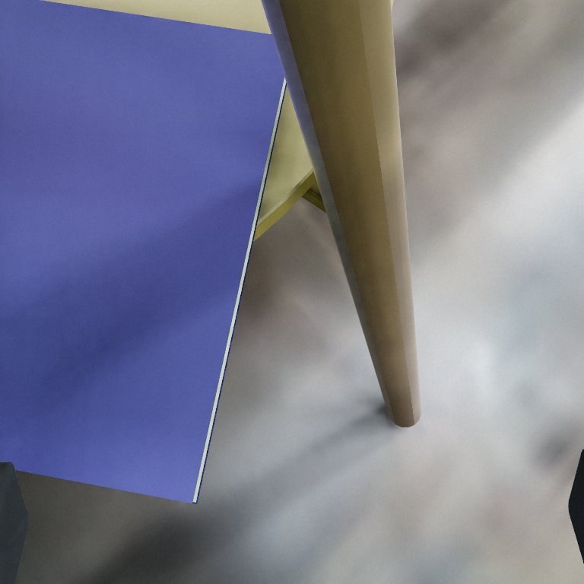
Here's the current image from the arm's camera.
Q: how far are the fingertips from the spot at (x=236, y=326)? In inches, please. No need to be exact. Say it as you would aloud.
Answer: Seventeen inches.
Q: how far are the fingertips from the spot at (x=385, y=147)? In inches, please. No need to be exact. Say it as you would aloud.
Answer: Six inches.
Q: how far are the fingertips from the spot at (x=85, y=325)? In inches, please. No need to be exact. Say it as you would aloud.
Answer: Six inches.
